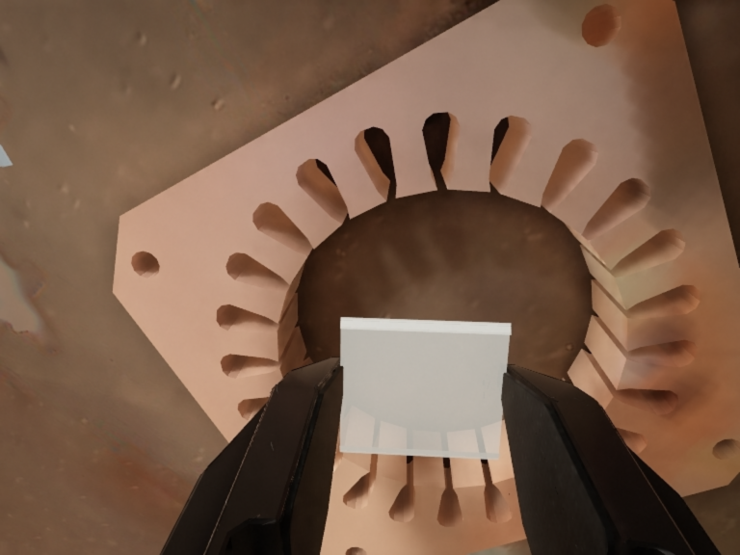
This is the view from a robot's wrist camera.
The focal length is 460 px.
Does the gap between the lens and the spot at (725,312) exceed 20 centimetres? Answer yes or no.
Answer:
no
How much farther away does the insulator sheet seen at (400,367) sit than the spot at (535,524)? Reply in plain English.
Answer:
About 2.4 centimetres.
Find the depth of the spot at (708,326). Reply in plain English.
Answer:
Its depth is about 10.1 centimetres.
Who is nearer to the camera, the spot at (129,240) or the empty stator core seen at (615,66)? Reply in plain English.
Answer:
Looks like the empty stator core seen at (615,66).
